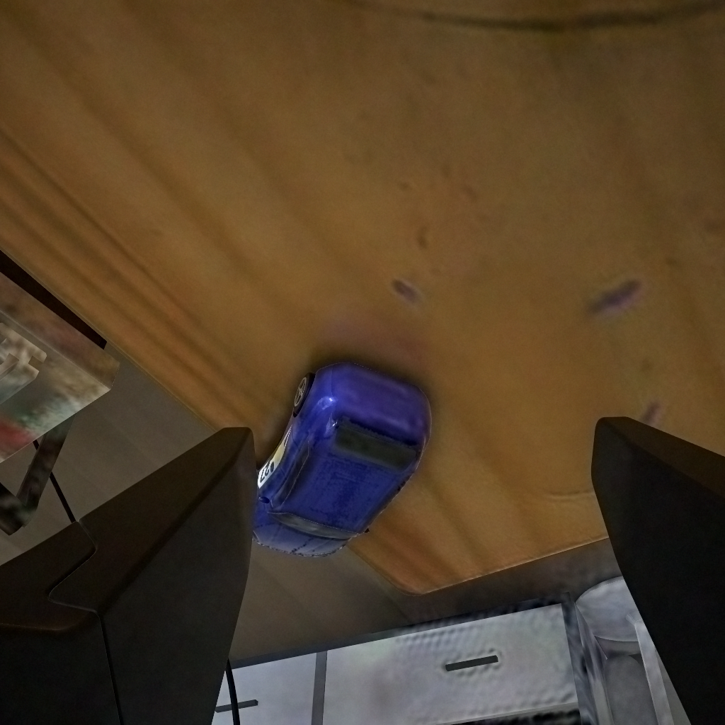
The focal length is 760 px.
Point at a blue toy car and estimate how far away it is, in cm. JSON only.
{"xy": [310, 500], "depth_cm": 18.2}
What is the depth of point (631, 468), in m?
0.094
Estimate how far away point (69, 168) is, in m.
0.149
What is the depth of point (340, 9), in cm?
12.7
